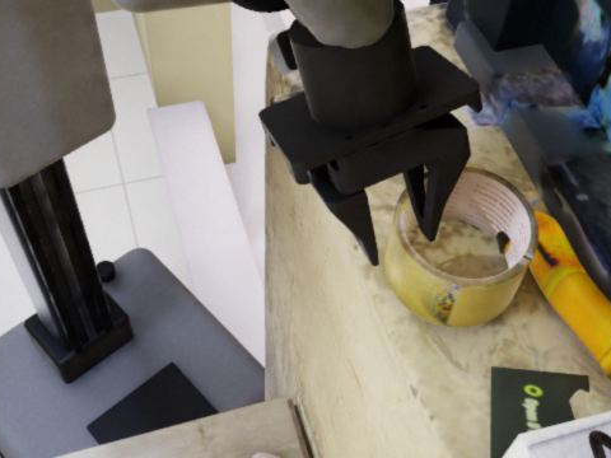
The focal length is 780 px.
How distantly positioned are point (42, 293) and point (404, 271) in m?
0.956

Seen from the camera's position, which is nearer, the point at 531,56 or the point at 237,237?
the point at 531,56

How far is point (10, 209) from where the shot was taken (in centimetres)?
110.1

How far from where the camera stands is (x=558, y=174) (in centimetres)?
51.9

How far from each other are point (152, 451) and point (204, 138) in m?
1.441

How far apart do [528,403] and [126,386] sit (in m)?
1.173

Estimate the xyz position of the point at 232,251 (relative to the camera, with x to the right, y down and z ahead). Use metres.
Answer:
(-0.182, 0.055, 1.951)

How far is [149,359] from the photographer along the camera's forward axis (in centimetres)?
154.2

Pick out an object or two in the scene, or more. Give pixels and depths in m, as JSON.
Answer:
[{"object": "tape roll", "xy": [472, 197], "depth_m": 0.504}, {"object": "orange elongated bar", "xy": [581, 291], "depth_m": 0.468}]

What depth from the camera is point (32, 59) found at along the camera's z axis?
791 mm

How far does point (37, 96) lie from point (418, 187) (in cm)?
52.3

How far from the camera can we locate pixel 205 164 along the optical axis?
2.111 metres

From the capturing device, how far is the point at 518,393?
1.498 ft

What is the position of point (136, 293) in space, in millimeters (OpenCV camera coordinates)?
(-350, 133, 1628)

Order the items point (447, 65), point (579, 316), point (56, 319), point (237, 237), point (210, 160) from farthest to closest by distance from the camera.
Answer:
point (210, 160)
point (237, 237)
point (56, 319)
point (579, 316)
point (447, 65)

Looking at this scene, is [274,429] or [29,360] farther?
[29,360]

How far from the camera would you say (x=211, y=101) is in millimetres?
2269

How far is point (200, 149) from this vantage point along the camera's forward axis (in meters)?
2.142
